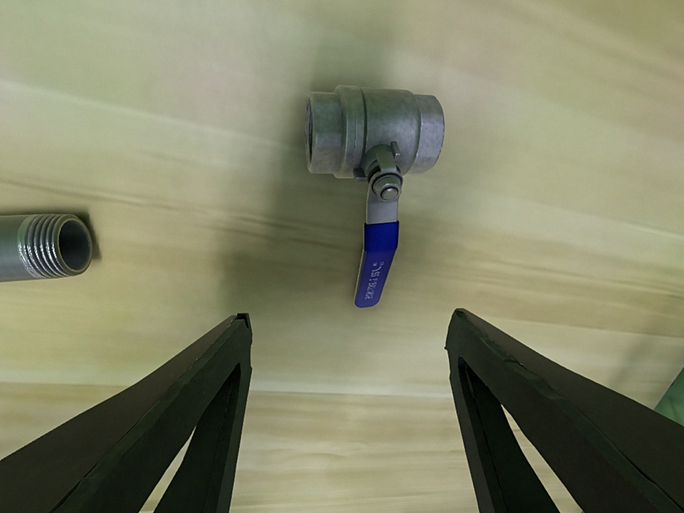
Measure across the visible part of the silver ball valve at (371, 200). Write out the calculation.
Real size ≈ 12.9 cm
Edge pixels: (367, 307), (376, 88)
Apparent size = √((376 − 367)² + (307 − 88)²) = 219 px
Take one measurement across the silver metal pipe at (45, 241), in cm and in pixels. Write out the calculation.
Real size ≈ 3.1 cm
Edge pixels: (44, 214), (47, 279)
Apparent size = √((47 − 44)² + (279 − 214)²) = 65 px
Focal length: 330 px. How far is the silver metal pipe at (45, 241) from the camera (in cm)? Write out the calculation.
Distance = focal length × real size / apparent size = 330 × 3.1 / 65 = 15.7 cm
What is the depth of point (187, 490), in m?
0.07
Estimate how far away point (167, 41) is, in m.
0.15
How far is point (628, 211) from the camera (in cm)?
24.3
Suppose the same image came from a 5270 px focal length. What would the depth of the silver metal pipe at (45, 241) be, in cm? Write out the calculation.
Distance = focal length × real size / apparent size = 5270 × 3.1 / 65 = 251.3 cm
